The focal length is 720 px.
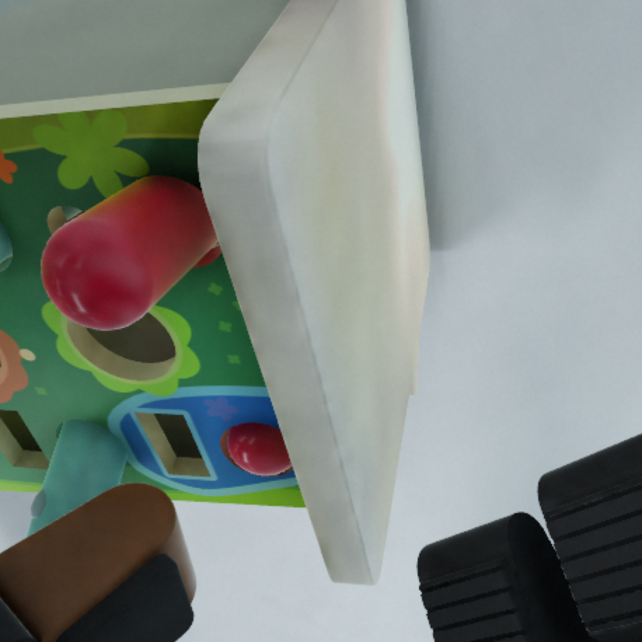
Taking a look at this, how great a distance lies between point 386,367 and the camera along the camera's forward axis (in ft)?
0.59

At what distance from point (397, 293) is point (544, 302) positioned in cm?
9.6

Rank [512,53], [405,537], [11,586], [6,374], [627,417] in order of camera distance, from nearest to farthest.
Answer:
[11,586]
[6,374]
[512,53]
[627,417]
[405,537]

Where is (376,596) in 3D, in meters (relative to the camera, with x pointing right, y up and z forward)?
(0.034, -0.171, 0.436)

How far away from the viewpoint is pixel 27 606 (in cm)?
10.4

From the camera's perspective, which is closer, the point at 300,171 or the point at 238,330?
the point at 300,171

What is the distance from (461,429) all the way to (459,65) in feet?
0.54

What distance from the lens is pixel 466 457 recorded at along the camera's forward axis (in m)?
0.34

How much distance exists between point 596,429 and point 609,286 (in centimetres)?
7.7

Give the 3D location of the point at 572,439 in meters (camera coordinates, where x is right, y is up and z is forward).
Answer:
(0.111, -0.052, 0.313)

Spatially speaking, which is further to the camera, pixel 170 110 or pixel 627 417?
pixel 627 417

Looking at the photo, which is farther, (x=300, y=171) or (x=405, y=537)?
(x=405, y=537)

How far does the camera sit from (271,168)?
101mm

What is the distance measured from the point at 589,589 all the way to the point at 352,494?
5.0cm

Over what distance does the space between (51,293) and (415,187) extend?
0.475 ft

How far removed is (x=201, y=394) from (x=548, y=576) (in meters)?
0.08

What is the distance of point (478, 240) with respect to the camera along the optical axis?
0.26 m

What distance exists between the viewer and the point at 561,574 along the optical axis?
0.13 m

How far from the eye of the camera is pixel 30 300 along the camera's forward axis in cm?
15.7

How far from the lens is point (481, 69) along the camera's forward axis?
220 mm

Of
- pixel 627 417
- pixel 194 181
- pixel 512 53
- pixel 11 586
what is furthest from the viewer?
pixel 627 417

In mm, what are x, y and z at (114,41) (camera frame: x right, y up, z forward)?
(-43, 58, 154)

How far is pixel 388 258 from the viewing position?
0.18 metres
